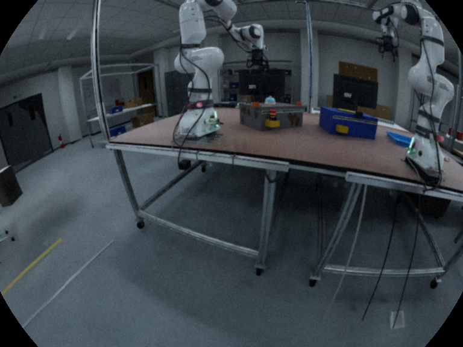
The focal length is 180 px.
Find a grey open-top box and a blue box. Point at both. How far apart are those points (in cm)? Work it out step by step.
Grey open-top box: pixel (287, 120), depth ≈ 91.4 cm
Blue box: pixel (345, 126), depth ≈ 77.9 cm
Difference in the image plane ≈ 29.1 cm
Depth difference = 91.4 - 77.9 = 13.5 cm
Straight-line distance = √(difference in the image plane² + depth difference²) = √(29.1² + 13.5²) = 32.1 cm
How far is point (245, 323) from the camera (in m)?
0.665
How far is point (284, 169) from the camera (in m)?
0.555
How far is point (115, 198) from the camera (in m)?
1.667
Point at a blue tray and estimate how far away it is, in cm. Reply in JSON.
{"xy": [404, 138], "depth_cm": 82.5}
